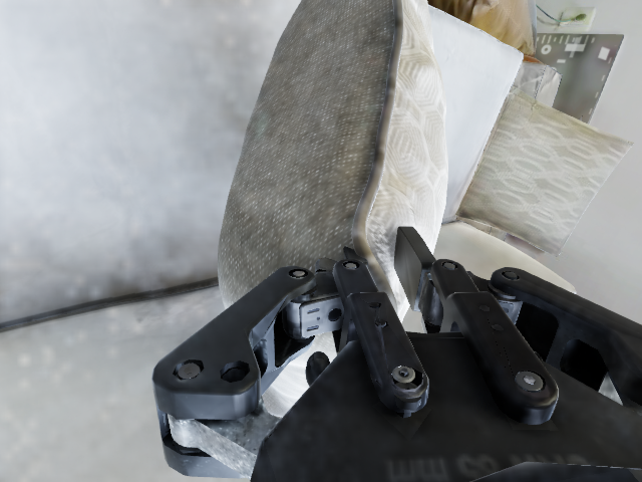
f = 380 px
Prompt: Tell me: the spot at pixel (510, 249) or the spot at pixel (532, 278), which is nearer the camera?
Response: spot at pixel (532, 278)

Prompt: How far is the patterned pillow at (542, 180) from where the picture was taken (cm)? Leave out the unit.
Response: 126.4

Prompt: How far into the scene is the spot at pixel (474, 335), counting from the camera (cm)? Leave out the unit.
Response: 9.1

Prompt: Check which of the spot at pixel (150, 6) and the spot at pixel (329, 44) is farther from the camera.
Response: spot at pixel (150, 6)

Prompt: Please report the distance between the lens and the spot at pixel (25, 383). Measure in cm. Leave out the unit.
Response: 46.1

